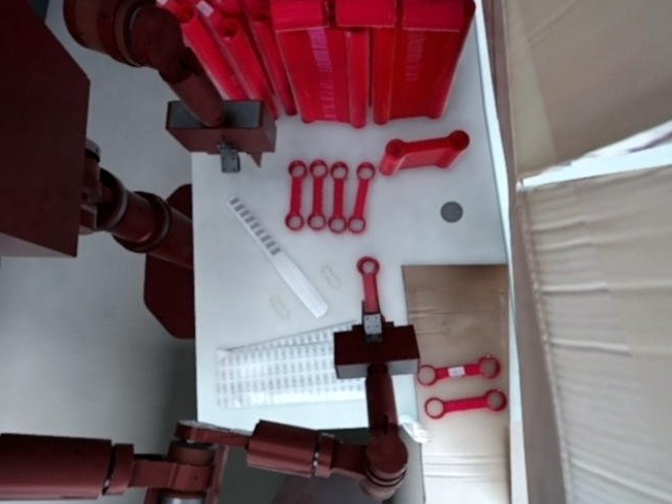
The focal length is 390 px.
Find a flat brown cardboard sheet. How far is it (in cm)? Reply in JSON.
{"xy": [462, 472], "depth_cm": 72.6}
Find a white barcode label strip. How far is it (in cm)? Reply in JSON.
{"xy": [307, 298], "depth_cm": 79.4}
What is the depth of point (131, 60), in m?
0.40
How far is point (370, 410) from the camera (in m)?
0.57
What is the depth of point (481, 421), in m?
0.73
